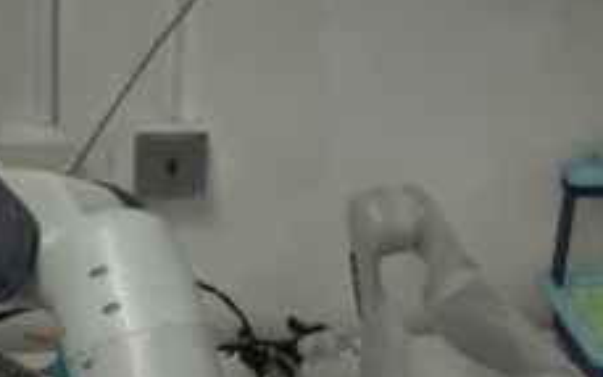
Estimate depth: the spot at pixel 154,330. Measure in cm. Roughly 95.7 centimeters.
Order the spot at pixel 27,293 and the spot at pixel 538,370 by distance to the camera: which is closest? The spot at pixel 27,293.
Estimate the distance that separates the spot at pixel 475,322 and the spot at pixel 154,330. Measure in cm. Roughly 70.0 centimeters.
